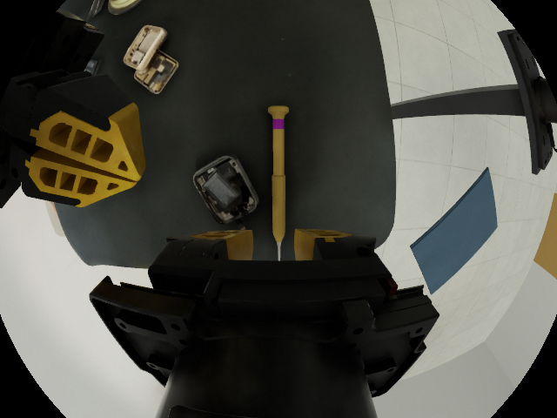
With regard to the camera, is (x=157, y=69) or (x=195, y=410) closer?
(x=195, y=410)

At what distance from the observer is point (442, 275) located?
2.959 feet

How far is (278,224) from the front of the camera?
15.3cm

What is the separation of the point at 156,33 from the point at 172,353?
210 mm

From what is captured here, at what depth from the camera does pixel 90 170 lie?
67mm

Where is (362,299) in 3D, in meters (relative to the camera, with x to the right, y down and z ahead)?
(0.020, 0.021, 0.042)

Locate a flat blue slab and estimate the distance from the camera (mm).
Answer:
(466,226), 796 mm

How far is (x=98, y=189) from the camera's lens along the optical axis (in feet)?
0.250

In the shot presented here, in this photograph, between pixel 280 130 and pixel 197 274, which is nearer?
pixel 197 274

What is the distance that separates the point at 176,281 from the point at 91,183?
83 millimetres

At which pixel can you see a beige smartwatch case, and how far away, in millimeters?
(146,43), 106 millimeters

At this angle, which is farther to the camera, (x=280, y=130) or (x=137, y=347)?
(x=280, y=130)

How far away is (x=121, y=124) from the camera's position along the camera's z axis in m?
0.066

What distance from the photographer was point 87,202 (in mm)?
75

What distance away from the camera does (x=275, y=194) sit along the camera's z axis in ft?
0.478

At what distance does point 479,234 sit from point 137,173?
1505 mm

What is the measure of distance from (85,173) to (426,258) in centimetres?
120.2

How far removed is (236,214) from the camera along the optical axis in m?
0.153

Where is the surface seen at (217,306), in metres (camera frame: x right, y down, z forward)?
(-0.014, 0.023, 0.043)
